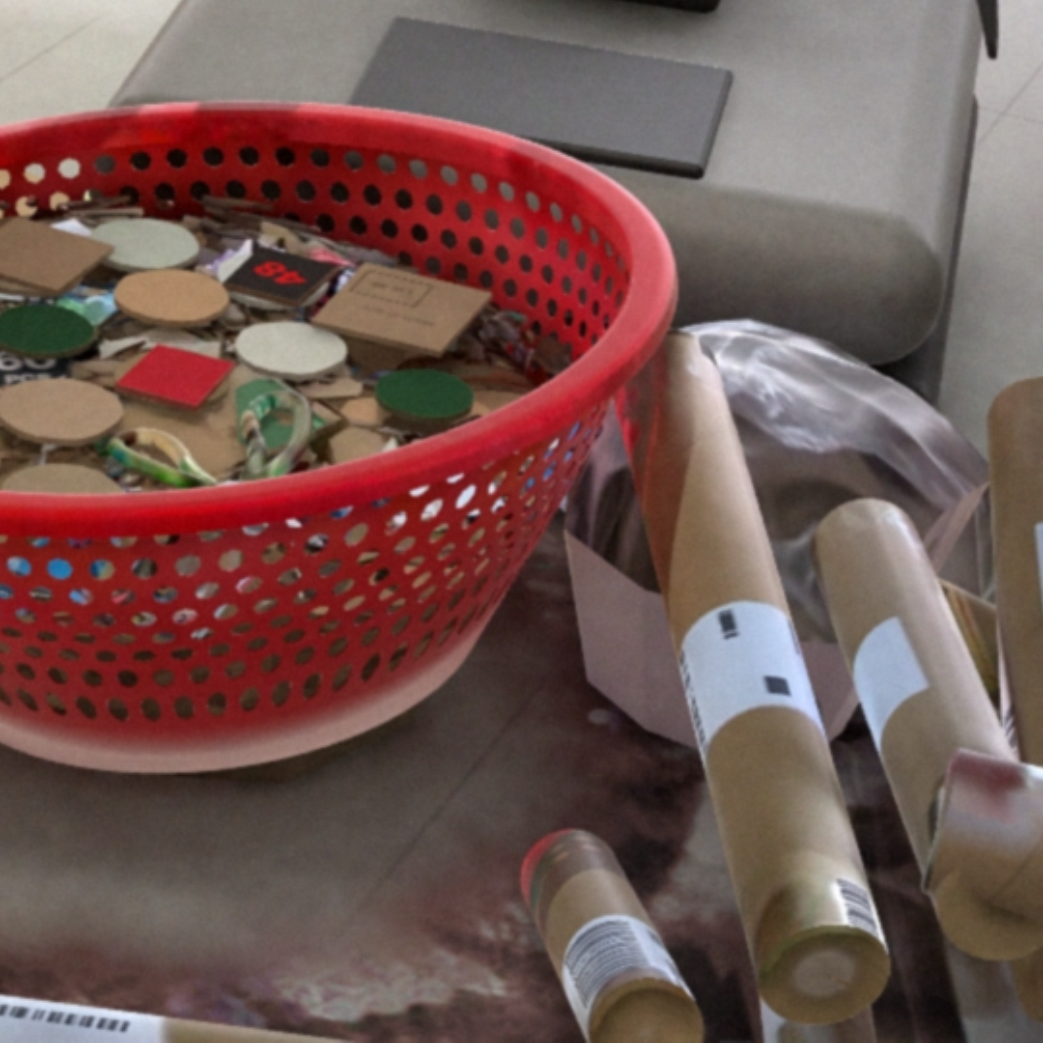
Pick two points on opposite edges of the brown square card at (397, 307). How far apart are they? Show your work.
Actual span ≈ 7.2 cm
Endpoints: (335, 293), (469, 325)
Apparent span = √((469 − 335)² + (325 − 293)²) = 138 px
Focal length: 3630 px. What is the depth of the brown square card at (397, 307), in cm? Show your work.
Distance from the camera = focal length × actual span ÷ apparent span = 3630 × 7.2 ÷ 138 = 189.4 cm
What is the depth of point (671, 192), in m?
1.941
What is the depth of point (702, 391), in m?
1.691
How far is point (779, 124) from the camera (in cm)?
202.8
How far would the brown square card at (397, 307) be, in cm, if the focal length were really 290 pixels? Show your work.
Distance from the camera = focal length × actual span ÷ apparent span = 290 × 7.2 ÷ 138 = 15.1 cm
